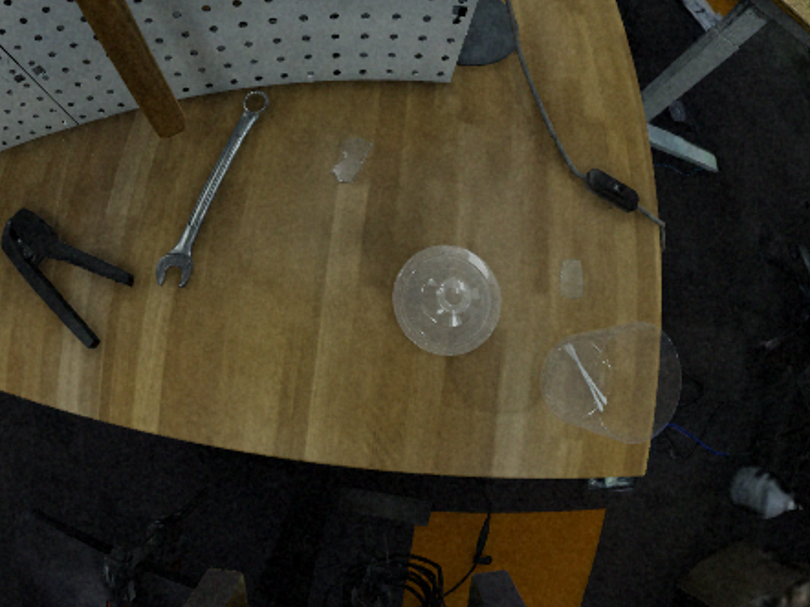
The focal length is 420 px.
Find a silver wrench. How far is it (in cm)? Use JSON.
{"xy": [248, 120], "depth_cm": 35.7}
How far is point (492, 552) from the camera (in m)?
1.041
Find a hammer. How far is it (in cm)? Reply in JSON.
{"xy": [118, 37], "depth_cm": 19.4}
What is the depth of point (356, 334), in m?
0.348
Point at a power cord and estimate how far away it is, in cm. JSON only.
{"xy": [625, 200], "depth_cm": 35.4}
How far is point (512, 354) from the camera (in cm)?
35.1
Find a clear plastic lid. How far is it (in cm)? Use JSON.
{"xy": [464, 312], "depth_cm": 32.9}
